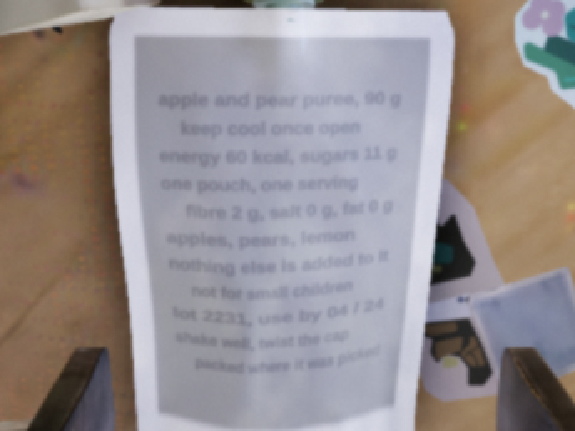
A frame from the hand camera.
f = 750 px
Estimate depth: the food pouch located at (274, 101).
Maybe 17.4 centimeters.
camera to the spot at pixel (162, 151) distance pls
17.7 centimeters, roughly.
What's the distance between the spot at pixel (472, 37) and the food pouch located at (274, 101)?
It comes to 5.3 centimeters.
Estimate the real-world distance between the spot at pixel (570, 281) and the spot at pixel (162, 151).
Roughly 11.6 centimeters.
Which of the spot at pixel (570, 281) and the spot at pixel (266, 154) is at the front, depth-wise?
The spot at pixel (266, 154), it seems.
